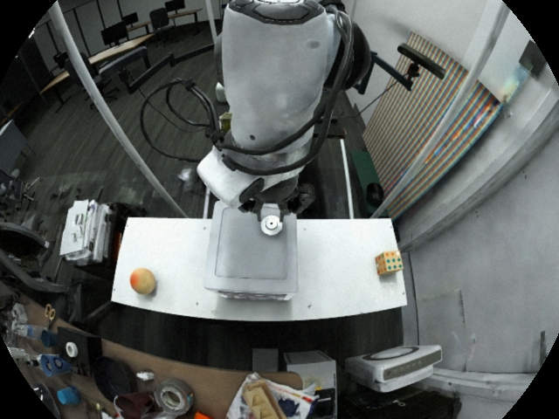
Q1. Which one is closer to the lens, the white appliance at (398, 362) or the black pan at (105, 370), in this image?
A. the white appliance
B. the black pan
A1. B

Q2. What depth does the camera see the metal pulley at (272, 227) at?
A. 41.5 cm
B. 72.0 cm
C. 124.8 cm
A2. A

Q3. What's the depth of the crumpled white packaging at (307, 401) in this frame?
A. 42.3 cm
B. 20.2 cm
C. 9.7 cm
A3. A

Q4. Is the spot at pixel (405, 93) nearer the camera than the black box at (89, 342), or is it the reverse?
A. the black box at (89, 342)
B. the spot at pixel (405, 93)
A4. A

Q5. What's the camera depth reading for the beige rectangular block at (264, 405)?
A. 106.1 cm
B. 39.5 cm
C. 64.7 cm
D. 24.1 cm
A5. B

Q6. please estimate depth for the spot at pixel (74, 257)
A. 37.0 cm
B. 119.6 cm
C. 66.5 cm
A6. C

